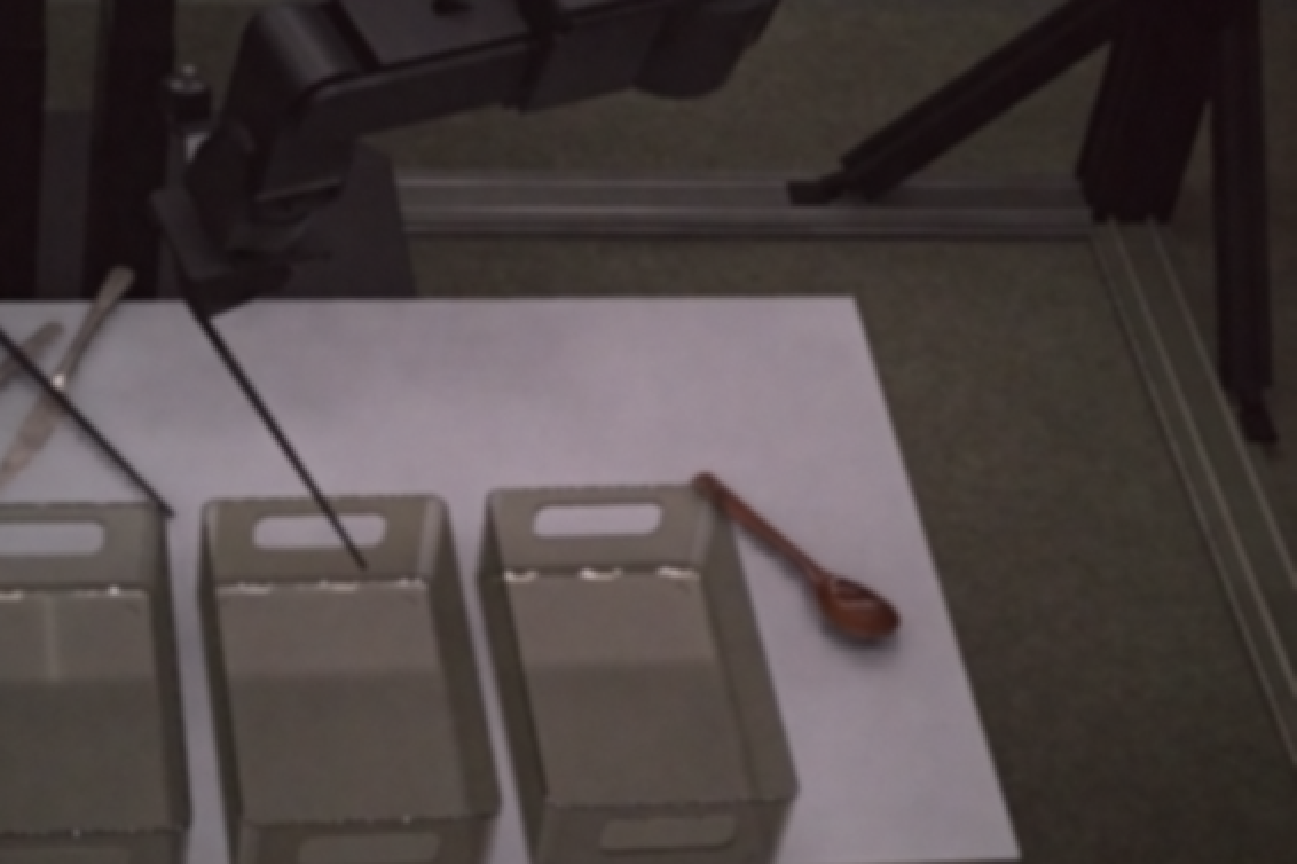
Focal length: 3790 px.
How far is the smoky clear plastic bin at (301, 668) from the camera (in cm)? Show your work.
Real span ≈ 16.0 cm
Opposite edges: (211, 712), (478, 680)
Apparent span = √((478 - 211)² + (712 - 680)²) = 269 px
Depth = focal length · real span / apparent span = 3790 · 16.0 / 269 = 225.4 cm
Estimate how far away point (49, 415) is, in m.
2.455
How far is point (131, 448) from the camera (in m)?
2.449
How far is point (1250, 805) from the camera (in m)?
3.225
